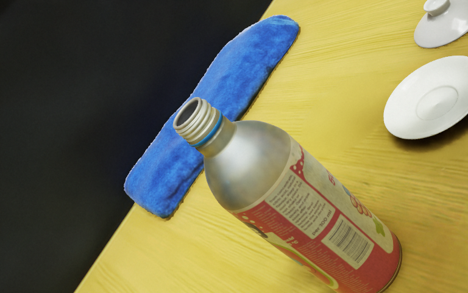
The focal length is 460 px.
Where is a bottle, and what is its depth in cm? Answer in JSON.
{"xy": [237, 172], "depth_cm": 27.8}
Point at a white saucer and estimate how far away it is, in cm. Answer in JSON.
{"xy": [422, 106], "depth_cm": 41.8}
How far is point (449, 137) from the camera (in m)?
0.383
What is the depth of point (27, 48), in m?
0.633
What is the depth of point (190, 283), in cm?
52.3
